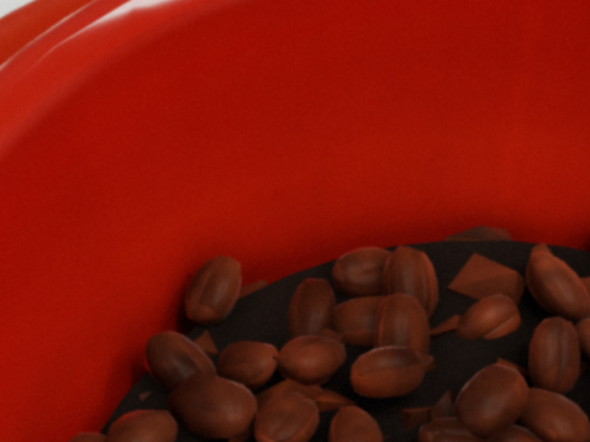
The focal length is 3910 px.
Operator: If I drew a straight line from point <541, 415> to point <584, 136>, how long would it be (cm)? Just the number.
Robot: 4.1
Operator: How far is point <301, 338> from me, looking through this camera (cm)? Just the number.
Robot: 47.2
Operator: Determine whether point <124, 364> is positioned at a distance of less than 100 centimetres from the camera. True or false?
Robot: true
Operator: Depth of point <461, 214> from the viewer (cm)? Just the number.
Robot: 49.2
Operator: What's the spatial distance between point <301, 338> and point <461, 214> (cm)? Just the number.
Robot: 3.2
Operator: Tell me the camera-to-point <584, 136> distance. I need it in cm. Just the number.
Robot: 48.7
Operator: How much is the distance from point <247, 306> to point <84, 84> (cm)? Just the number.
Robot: 3.9
